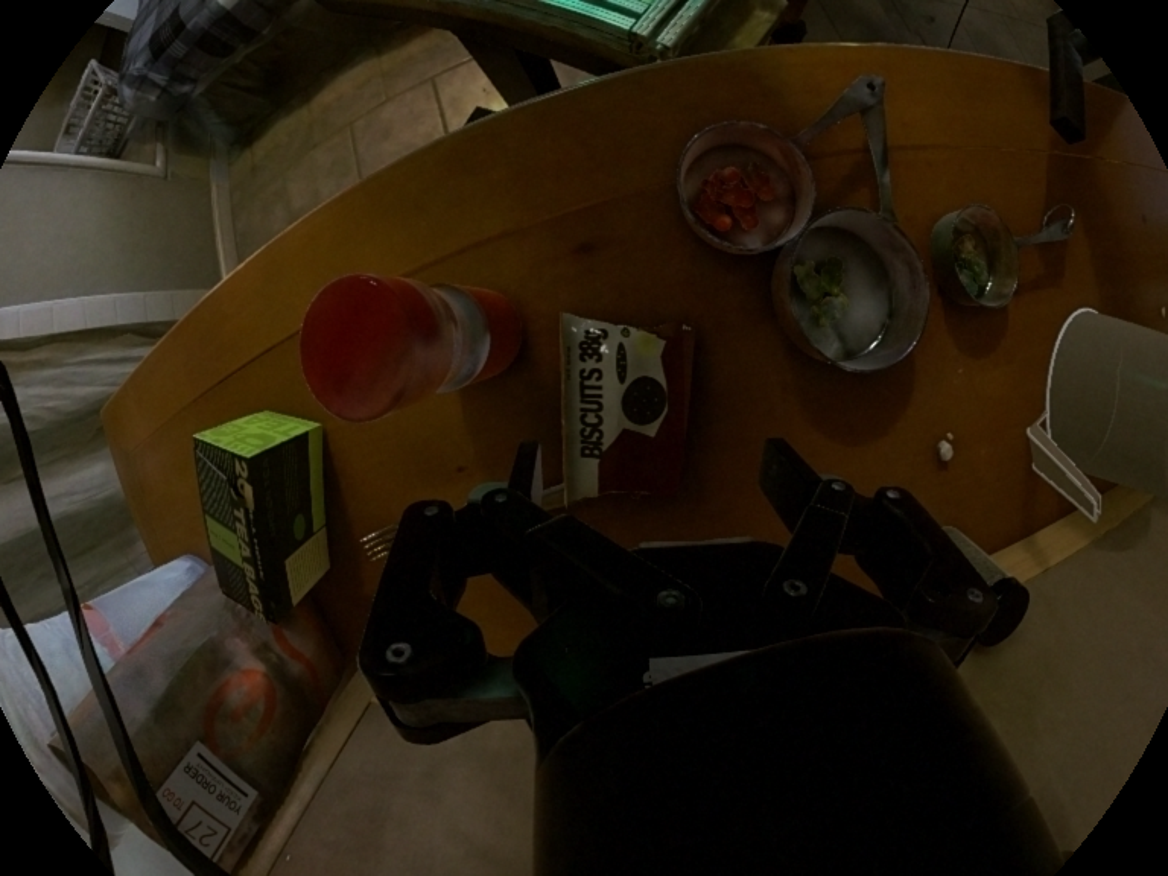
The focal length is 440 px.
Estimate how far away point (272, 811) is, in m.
0.189
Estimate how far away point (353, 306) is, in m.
0.131
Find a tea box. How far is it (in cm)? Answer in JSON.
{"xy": [271, 549], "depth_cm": 22.5}
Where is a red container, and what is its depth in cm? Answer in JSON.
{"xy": [495, 349], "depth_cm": 20.9}
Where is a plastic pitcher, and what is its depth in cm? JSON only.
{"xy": [1072, 405], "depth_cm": 17.5}
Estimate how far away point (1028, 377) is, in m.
0.203
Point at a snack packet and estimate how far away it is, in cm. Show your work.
Pixel: (631, 391)
Edges: (627, 327), (627, 492)
Apparent span = 492 - 327 = 165 px
True span ≈ 8.6 cm
Depth = focal length * true span / apparent span = 440 * 8.6 / 165 = 22.9 cm
